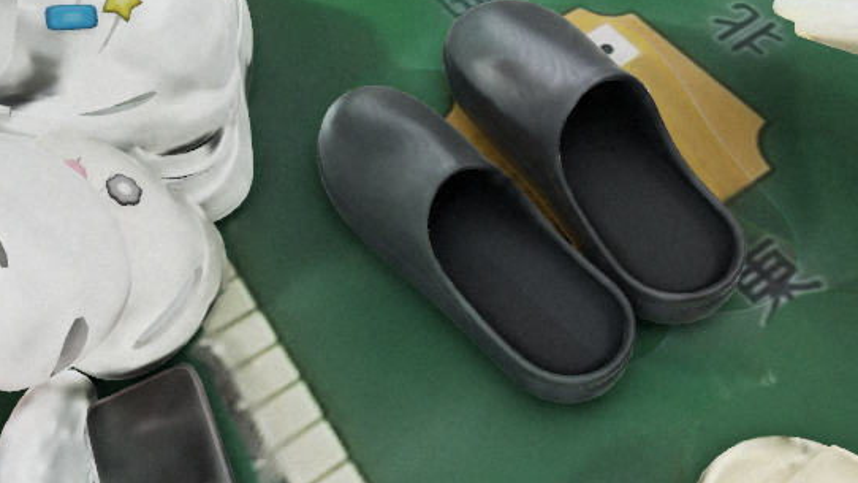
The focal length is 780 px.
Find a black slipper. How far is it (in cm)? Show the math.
Position in the image: (567, 149)
Endpoints: (475, 6), (724, 302)
Size in pixels = √((724 − 475)² + (302 − 6)²) = 387 px
True size ≈ 28.5 cm
Depth = focal length × true size ÷ size in pixels = 780 × 28.5 ÷ 387 = 57.4 cm
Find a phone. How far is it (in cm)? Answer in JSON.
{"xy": [136, 455], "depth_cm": 49.7}
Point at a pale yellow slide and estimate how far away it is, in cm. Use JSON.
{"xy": [830, 18], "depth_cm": 53.4}
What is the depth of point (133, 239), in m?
0.518
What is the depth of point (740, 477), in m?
0.462
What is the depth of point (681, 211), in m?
0.560
